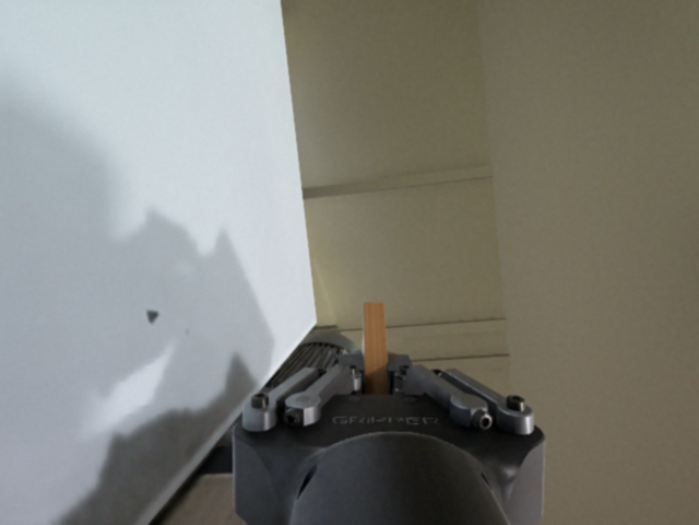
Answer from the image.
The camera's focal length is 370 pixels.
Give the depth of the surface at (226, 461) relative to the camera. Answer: 0.212 meters
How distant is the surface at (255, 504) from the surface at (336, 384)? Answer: 0.046 meters
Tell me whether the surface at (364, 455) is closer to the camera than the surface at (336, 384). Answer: yes
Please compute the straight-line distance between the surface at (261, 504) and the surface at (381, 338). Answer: 0.101 meters
